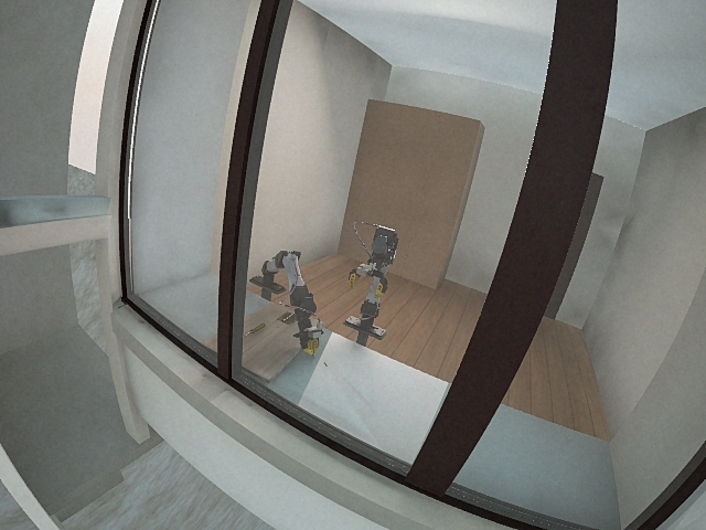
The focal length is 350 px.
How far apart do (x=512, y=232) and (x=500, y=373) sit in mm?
302

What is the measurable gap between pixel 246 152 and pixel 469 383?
79.5cm

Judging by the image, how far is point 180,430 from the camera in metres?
1.384

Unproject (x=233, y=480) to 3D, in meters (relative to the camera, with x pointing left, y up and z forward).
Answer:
(0.529, -0.953, 1.275)

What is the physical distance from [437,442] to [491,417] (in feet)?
0.538

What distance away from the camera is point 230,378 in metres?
1.129

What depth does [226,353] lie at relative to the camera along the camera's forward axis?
108.6 centimetres

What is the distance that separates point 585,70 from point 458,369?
66.5 centimetres

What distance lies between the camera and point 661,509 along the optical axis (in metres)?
0.514

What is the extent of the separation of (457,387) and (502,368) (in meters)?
0.115

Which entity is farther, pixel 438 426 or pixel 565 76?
pixel 438 426

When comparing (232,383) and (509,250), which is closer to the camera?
(509,250)

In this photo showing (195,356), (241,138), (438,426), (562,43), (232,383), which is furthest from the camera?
(195,356)

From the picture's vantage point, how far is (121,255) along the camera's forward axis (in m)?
1.340

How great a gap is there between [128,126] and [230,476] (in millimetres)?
1555

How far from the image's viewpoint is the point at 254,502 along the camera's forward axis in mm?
1252

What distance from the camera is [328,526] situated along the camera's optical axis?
1048 mm

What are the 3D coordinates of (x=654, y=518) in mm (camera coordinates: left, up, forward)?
(-841, -706, 519)

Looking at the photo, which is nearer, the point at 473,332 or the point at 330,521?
the point at 473,332

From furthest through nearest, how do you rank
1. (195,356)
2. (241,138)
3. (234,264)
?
1. (195,356)
2. (234,264)
3. (241,138)

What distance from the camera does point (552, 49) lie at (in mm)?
485

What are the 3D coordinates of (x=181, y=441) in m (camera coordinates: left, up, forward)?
(0.842, -0.864, 1.420)

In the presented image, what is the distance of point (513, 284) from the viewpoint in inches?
24.73
